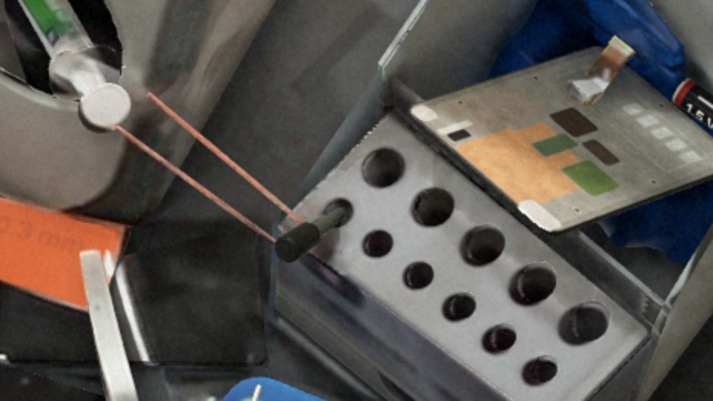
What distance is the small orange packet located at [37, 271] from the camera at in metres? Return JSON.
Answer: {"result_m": 2.21}
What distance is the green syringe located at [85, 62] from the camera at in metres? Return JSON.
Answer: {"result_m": 2.17}
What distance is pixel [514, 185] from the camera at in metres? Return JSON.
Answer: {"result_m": 2.11}
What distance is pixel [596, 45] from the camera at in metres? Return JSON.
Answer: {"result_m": 2.24}
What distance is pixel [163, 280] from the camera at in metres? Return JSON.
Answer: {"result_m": 2.22}
